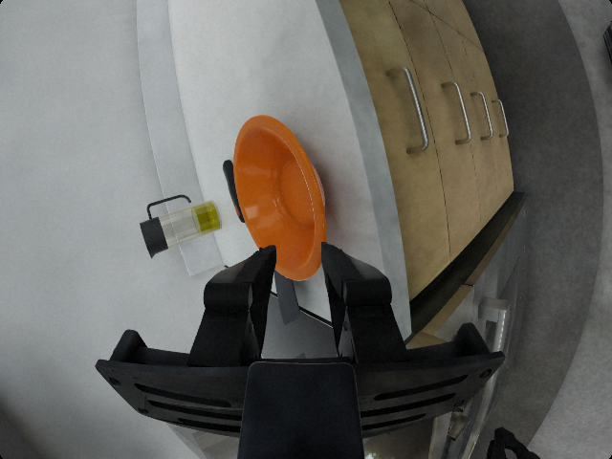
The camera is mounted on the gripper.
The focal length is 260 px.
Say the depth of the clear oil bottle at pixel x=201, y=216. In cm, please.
Roughly 55.0 cm.
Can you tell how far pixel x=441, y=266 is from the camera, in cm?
Roughly 33.2 cm.
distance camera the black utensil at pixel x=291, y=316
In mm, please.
Roughly 331 mm.
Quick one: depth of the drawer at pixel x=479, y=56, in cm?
Roughly 49.7 cm.
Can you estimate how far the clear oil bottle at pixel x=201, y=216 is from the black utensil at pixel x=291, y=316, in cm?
Roughly 33.7 cm.
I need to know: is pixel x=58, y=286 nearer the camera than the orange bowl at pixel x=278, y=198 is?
No.
